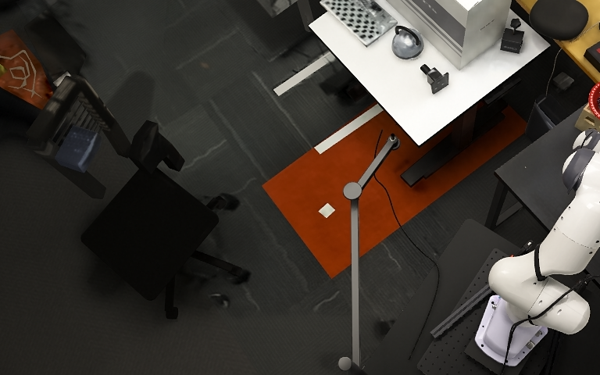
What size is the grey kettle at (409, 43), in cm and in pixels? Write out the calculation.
Actual span ≈ 12.8 cm
Edges: (392, 40), (423, 47)
Span in the image = √((423 - 392)² + (47 - 40)²) = 32 px
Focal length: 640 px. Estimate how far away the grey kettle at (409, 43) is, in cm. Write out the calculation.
Distance = focal length × actual span / span in the image = 640 × 12.8 / 32 = 256.0 cm
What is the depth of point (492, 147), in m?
3.138
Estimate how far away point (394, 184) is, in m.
3.162
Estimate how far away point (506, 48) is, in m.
2.567
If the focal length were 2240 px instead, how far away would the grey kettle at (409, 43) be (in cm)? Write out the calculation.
Distance = focal length × actual span / span in the image = 2240 × 12.8 / 32 = 896.0 cm
